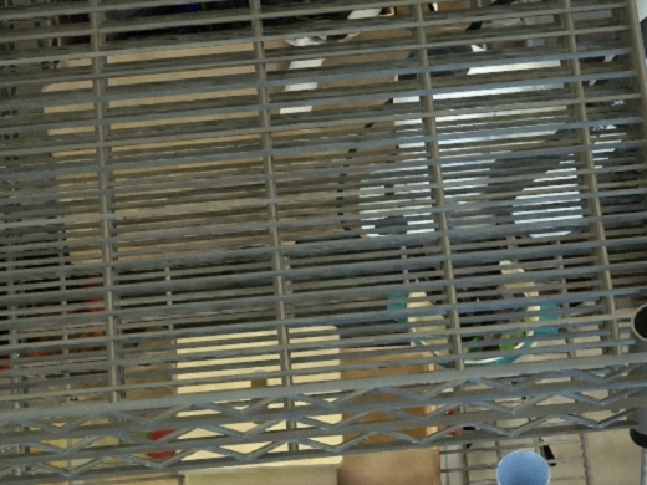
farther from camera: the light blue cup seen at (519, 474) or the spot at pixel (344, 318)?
The light blue cup seen at (519, 474).
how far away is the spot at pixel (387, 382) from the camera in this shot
2.37m.
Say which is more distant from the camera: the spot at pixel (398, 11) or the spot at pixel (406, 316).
The spot at pixel (398, 11).
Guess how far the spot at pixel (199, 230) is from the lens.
2.45m.
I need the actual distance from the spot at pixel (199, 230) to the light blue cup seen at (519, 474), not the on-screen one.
0.95m.
